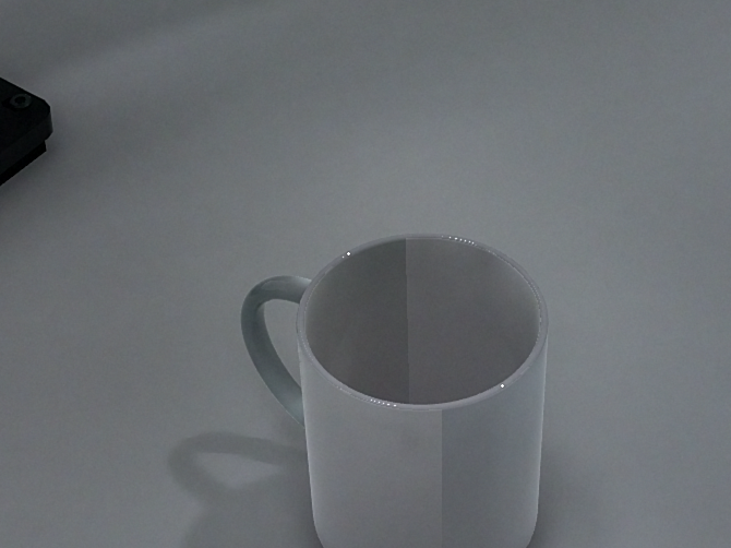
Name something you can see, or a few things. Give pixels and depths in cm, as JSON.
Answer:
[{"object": "white mug", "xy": [398, 437], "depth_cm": 68.5}]

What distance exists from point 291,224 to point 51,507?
0.167 m

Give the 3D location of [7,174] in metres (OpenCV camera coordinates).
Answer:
(-0.147, -0.041, 0.905)

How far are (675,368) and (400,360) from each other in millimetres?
114

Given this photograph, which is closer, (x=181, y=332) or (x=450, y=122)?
(x=181, y=332)

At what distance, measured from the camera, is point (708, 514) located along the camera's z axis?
767 mm

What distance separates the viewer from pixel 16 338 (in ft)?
2.758

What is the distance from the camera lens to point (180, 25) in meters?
0.980

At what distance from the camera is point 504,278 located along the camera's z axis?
728 mm

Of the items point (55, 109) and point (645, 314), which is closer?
point (645, 314)

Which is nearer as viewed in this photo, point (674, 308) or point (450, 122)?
point (674, 308)

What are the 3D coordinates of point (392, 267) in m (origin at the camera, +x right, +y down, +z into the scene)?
(0.009, -0.002, 0.740)

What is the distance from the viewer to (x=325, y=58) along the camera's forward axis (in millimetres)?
960

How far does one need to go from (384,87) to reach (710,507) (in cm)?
26.3

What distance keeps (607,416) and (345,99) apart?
21.0 centimetres

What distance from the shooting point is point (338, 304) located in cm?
73.6

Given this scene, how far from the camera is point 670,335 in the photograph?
32.73 inches

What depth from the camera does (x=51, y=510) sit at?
778 mm
